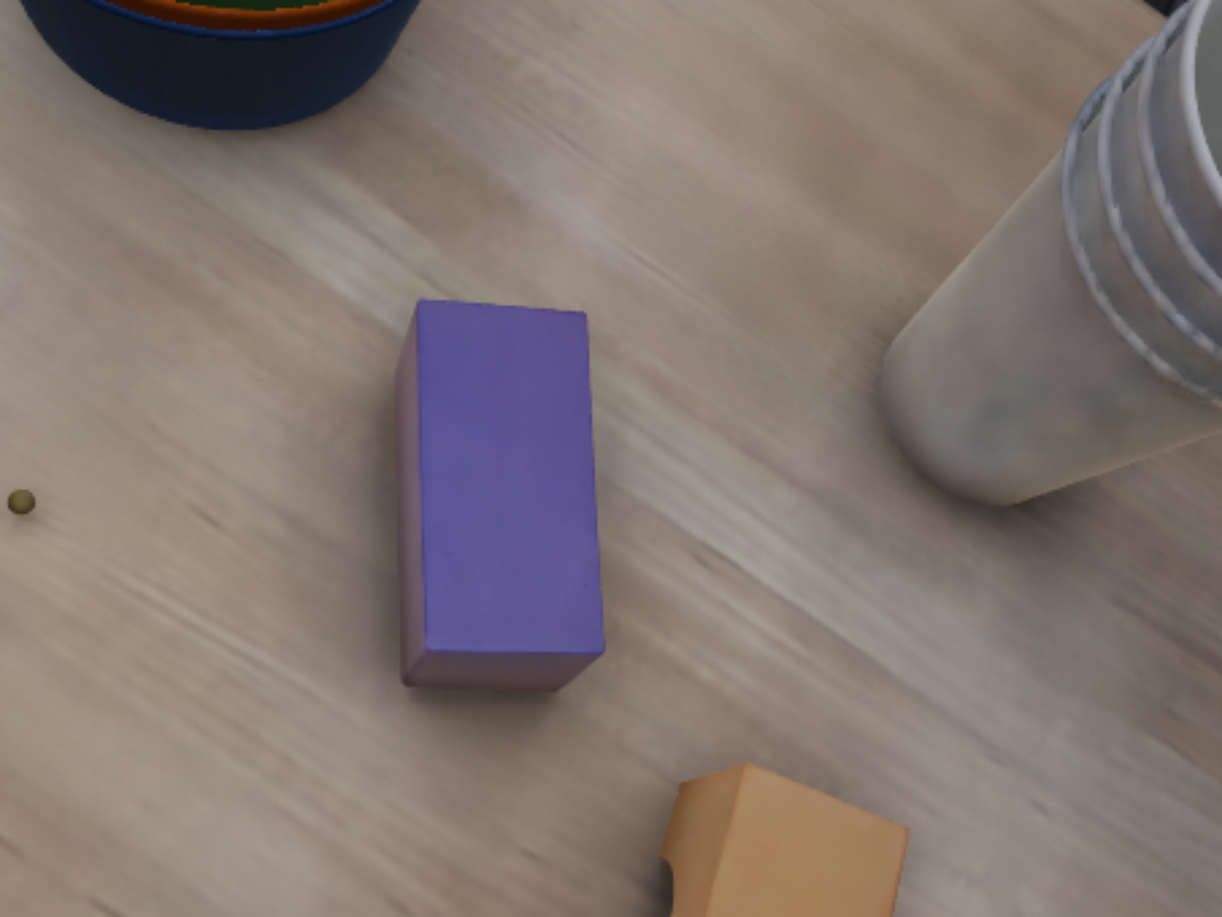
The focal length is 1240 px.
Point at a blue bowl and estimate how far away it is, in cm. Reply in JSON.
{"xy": [204, 82], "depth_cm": 27.3}
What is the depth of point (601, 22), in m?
0.334
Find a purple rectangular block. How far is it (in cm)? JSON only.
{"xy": [477, 390], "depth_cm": 25.6}
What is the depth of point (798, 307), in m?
0.324
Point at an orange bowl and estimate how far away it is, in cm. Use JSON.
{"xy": [174, 14], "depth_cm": 24.6}
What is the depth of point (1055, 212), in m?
0.243
